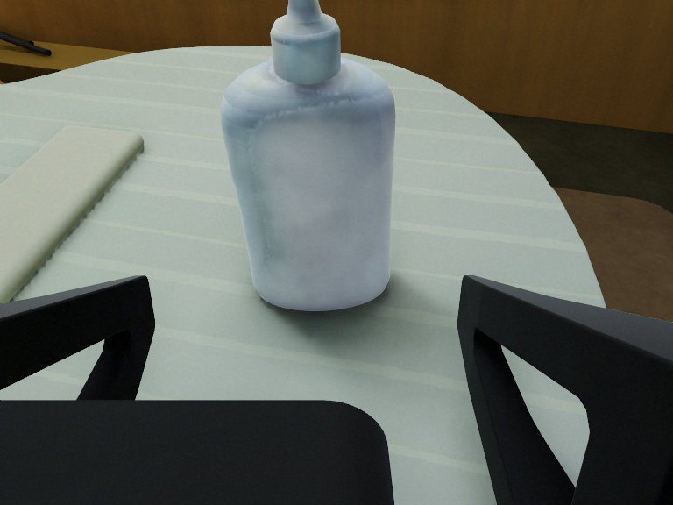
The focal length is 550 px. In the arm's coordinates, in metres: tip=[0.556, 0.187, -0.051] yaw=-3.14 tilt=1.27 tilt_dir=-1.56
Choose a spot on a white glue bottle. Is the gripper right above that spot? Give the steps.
White glue bottle: pixel (336, 151)
Spot straight below the gripper: (311, 389)
Error right in the image ≈ 0.008 m
Error up in the image ≈ 0.029 m
Image right, in the arm's axes = (cos(yaw), sin(yaw)) = (cos(-3.14), sin(-3.14)) = (-1.000, -0.002)
Image up, in the arm's axes = (-sin(yaw), cos(yaw)) = (0.002, -1.000)
Move = error right × image right + error up × image up = 0.008 × (-1.000, -0.002) + 0.029 × (0.002, -1.000) = (-0.008, -0.029) m
Goal = tip + move = (0.556, 0.187) + (-0.008, -0.029) = (0.548, 0.158) m
Length of the move = √((-0.008)² + (-0.029)²) = 0.030 m
Lined up (within 0.02 m)? 0.030 ≥ 0.02, so no
